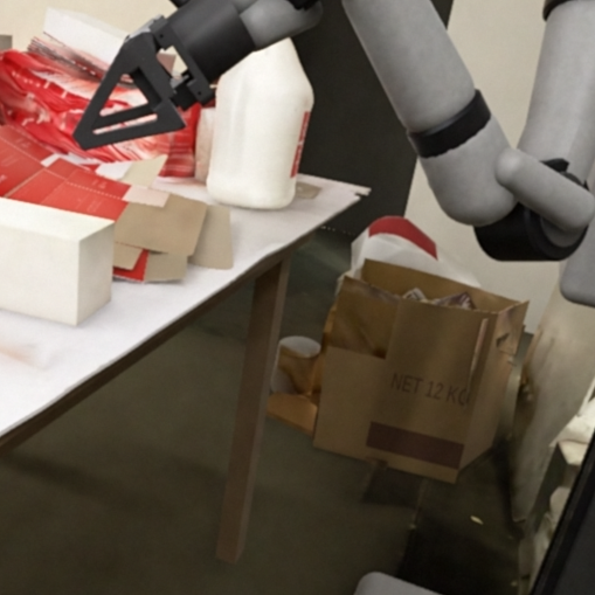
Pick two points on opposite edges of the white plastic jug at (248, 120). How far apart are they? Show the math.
Real size ≈ 14.5 cm
Endpoints: (215, 117), (306, 127)
Size in the image = sqrt((306 - 215)^2 + (127 - 117)^2) = 92 px
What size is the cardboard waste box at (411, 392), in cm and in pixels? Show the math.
Real size ≈ 61.6 cm
Endpoints: (392, 467), (441, 275)
Size in the image = sqrt((441 - 392)^2 + (467 - 275)^2) = 198 px
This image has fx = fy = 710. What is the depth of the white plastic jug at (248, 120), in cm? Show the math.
Distance = focal length * real size / size in the image = 710 * 14.5 / 92 = 111.9 cm
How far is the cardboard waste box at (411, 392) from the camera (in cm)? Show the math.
Distance = focal length * real size / size in the image = 710 * 61.6 / 198 = 220.9 cm
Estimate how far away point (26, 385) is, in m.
0.551
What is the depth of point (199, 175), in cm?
130.0
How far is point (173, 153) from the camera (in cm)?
126.9
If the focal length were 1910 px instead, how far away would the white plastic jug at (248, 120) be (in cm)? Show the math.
Distance = focal length * real size / size in the image = 1910 * 14.5 / 92 = 301.0 cm
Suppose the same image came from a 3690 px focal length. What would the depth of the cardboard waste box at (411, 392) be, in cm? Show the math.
Distance = focal length * real size / size in the image = 3690 * 61.6 / 198 = 1148.0 cm
